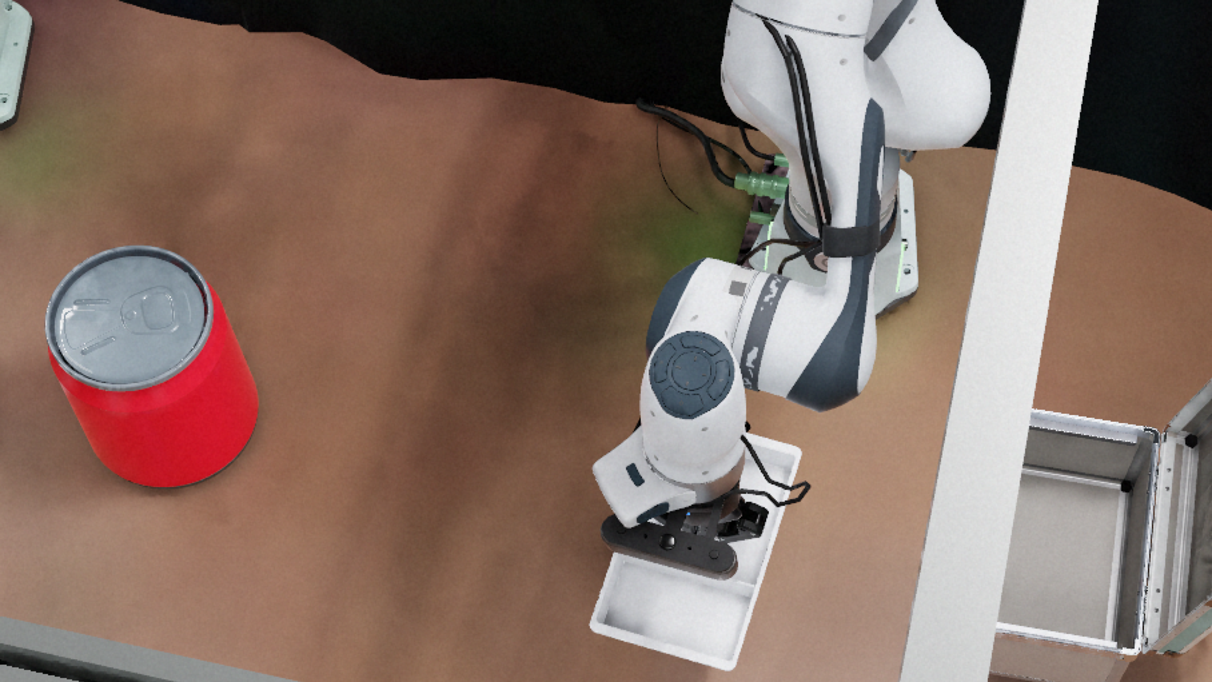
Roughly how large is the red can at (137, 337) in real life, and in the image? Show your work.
True size ~ 26.0 cm
Endpoints: (96, 254), (208, 478)
Size in the image = sqrt((208 - 96)**2 + (478 - 254)**2) = 250 px
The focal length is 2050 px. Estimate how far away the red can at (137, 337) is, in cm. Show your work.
Depth = focal length * true size / size in the image = 2050 * 26.0 / 250 = 213.2 cm
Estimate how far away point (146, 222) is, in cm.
231.4
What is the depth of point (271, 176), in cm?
234.2
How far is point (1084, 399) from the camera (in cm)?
222.2
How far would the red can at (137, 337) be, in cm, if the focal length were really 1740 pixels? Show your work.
Depth = focal length * true size / size in the image = 1740 * 26.0 / 250 = 181.0 cm
